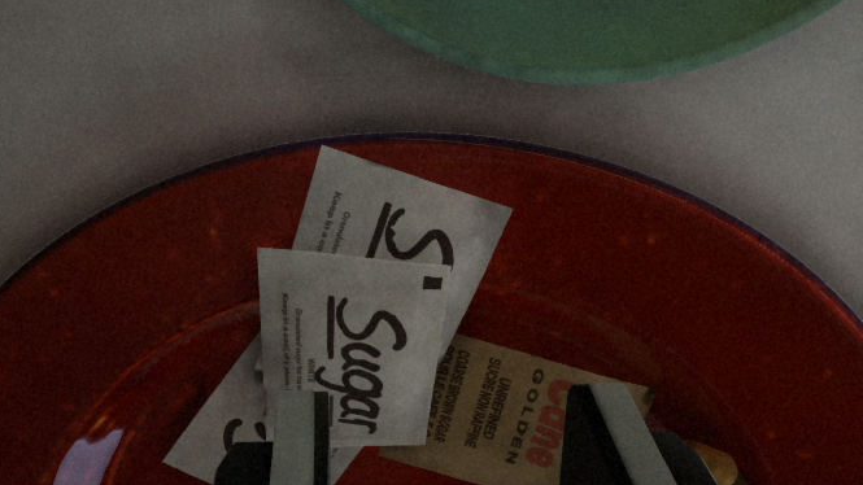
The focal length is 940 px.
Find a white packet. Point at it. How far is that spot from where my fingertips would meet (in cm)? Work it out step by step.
Where the fingertips would meet: pixel (452, 437), depth ≈ 12.2 cm
White packet: pixel (392, 328), depth ≈ 20.5 cm
Ahead = object depth - fingertip depth = 20.5 - 12.2 = 8.3 cm
Right of the fingertips ≈ -0.5 cm
Down from the fingertips ≈ -0.4 cm
Distance = sqrt(ahead^2 + right^2 + down^2) = sqrt(8.3^2 + (-0.5)^2 + (-0.4)^2) = 8.3 cm
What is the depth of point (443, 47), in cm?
14.4
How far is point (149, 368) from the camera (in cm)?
22.1
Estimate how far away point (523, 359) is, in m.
0.22
